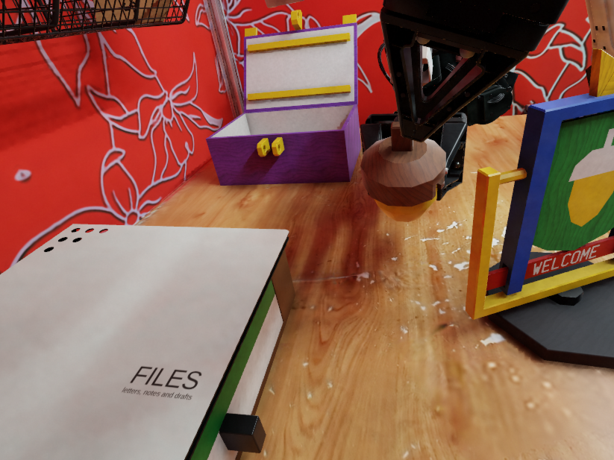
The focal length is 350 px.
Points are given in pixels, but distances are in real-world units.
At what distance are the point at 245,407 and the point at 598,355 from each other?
259 mm

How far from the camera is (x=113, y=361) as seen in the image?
9.02 inches

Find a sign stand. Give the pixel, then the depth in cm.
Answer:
(601, 320), 26.5 cm

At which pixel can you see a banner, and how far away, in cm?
(543,265), 27.1 cm

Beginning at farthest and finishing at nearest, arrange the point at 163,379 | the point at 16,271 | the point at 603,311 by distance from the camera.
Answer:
the point at 16,271 → the point at 603,311 → the point at 163,379

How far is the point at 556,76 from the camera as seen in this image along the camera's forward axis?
74.3 cm

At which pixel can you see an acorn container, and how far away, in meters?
[392, 183], 0.256 meters

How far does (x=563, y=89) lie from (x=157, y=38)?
0.893 m

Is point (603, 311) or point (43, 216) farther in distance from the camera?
point (43, 216)

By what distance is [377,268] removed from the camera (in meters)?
0.388

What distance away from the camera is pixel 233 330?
0.237 m

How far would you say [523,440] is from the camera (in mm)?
224

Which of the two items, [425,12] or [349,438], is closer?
[425,12]

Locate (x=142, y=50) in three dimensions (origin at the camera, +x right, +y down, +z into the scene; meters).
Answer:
(-0.285, -0.318, 0.621)

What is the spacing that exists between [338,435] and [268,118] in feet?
1.997

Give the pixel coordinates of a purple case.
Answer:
(323, 134)

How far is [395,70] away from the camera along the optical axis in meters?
0.174

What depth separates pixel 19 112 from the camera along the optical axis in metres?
0.432

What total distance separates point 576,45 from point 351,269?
0.776 m

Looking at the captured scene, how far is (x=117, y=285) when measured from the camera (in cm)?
29.1

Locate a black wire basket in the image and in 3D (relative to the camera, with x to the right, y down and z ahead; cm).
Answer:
(22, 30), at (-24.5, -17.4, 31.4)

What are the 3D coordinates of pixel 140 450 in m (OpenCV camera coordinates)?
(-0.078, 0.105, 0.182)
